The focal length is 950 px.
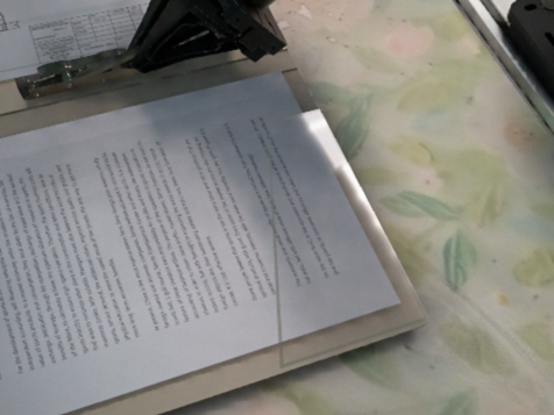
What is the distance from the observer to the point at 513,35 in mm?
758

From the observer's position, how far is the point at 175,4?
25.30 inches

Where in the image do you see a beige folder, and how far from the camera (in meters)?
(349,308), 0.597 meters

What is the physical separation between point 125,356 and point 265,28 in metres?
0.236

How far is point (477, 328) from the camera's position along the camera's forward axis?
619mm

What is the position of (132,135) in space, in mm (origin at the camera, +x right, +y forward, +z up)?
(-101, 665, 50)

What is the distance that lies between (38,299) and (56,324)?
0.022 meters

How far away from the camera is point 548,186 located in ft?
2.251

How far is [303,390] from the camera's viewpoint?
1.922 ft

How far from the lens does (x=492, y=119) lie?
71.6cm

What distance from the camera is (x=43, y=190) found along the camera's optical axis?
634 millimetres

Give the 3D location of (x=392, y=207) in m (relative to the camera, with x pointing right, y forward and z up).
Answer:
(0.082, 0.665, 0.000)

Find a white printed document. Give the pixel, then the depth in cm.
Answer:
(114,214), 62.7 cm

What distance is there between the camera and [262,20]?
642mm

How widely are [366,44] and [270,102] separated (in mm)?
106

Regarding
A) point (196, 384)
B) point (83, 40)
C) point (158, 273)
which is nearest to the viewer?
point (196, 384)

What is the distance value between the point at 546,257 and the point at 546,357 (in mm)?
77

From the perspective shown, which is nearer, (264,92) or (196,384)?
(196,384)

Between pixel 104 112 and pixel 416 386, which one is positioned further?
pixel 104 112
